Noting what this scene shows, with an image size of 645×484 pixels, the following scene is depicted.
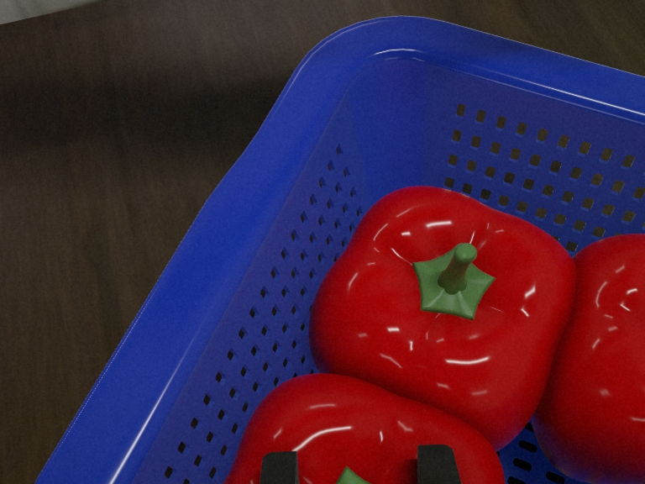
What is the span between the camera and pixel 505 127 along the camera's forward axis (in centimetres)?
24.2

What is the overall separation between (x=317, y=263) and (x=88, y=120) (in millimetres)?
187

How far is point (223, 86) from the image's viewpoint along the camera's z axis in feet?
1.240

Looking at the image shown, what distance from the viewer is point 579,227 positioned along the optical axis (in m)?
0.330

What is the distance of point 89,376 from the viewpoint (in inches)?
11.88

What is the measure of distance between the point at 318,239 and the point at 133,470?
0.093m

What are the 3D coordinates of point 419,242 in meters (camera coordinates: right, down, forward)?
(0.028, 0.000, 0.216)

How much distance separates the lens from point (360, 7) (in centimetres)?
40.4

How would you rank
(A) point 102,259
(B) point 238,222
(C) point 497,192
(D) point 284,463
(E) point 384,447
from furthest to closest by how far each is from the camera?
(A) point 102,259
(C) point 497,192
(B) point 238,222
(E) point 384,447
(D) point 284,463

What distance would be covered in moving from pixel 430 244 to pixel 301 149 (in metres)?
0.047

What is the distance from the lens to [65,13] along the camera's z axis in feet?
1.341

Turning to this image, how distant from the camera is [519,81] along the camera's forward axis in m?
0.231

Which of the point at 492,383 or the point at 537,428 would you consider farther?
the point at 537,428

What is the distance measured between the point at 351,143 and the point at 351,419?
0.098 meters

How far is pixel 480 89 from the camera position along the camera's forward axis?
0.777 feet

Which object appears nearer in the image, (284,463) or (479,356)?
(284,463)

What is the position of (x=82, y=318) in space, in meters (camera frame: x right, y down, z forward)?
(-0.102, 0.033, 0.315)
